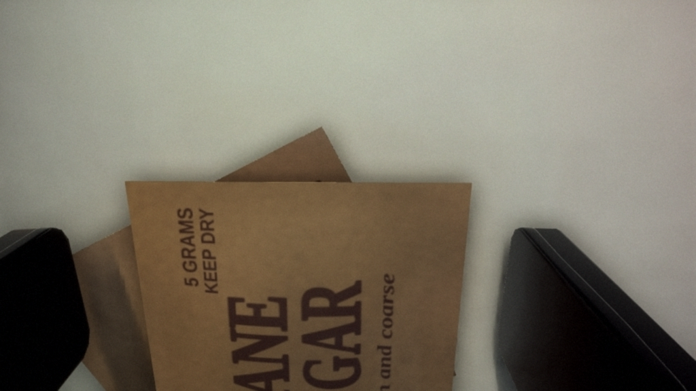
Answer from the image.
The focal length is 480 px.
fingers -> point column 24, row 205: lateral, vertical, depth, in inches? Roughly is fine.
left: 2, up: 0 and forward: 0
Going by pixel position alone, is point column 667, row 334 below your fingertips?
yes
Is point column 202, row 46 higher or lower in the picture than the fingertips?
higher
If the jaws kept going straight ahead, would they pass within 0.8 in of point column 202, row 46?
no
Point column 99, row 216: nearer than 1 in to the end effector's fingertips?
no
